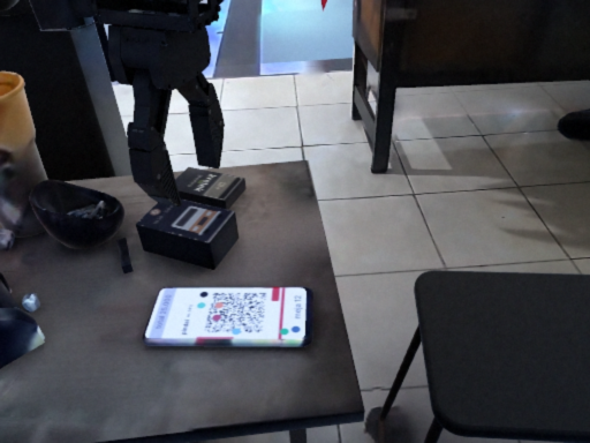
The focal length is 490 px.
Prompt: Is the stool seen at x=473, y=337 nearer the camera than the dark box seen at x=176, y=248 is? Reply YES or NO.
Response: NO

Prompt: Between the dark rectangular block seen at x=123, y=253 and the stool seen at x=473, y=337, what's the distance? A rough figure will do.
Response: Estimated: 21 in.

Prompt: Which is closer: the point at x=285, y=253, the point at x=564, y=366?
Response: the point at x=285, y=253

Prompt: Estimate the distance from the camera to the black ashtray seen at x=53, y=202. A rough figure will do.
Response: 23 in or so.

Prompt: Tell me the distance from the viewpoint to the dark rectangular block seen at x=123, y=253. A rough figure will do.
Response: Around 21 in.

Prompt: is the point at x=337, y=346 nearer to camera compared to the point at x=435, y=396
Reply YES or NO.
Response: YES

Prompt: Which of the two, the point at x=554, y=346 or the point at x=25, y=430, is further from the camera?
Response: The point at x=554, y=346 is deeper.

